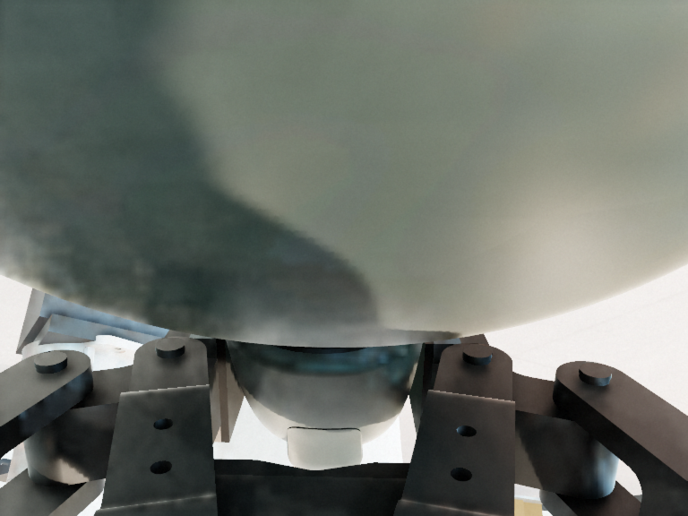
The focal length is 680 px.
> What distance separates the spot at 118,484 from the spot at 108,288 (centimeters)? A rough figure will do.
2 centimeters
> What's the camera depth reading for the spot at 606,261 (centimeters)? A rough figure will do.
7 centimeters
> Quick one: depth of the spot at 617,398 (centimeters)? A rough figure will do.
10 centimeters
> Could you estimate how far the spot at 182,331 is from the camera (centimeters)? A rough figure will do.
9 centimeters
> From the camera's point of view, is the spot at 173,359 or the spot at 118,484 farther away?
the spot at 173,359
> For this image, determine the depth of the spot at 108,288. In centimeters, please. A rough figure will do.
7 centimeters
